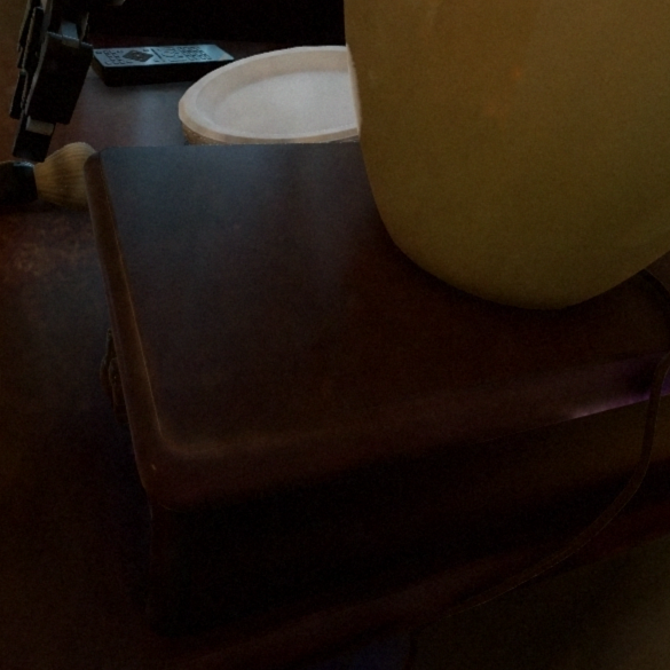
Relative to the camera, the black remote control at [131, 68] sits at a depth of 26.7 in.
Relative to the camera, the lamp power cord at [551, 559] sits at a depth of 13.4 in.
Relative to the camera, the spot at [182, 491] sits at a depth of 8.9 in.
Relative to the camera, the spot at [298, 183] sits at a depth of 14.6 in.
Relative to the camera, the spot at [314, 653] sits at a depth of 12.7 in.
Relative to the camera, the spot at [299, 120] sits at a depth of 24.3 in.
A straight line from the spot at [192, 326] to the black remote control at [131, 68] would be 20.9 in long.
